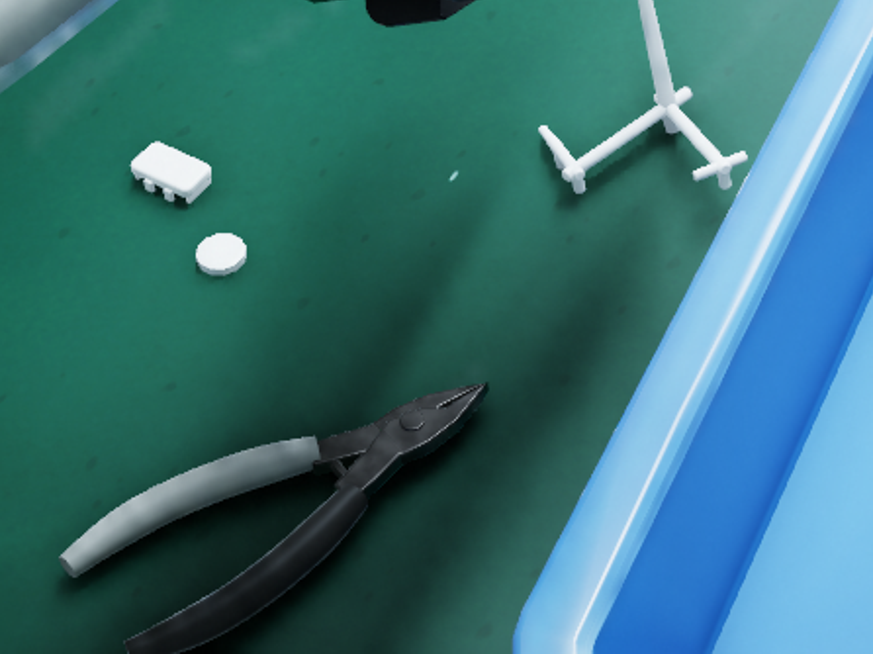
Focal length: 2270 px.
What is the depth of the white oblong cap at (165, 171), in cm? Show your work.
Real span ≈ 2.4 cm
Edges: (137, 157), (203, 190)
Apparent span = √((203 - 137)² + (190 - 157)²) = 74 px
Depth = focal length × real span / apparent span = 2270 × 2.4 / 74 = 73.6 cm
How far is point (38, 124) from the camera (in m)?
0.737
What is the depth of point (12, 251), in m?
0.696
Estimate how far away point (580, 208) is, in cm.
68.9
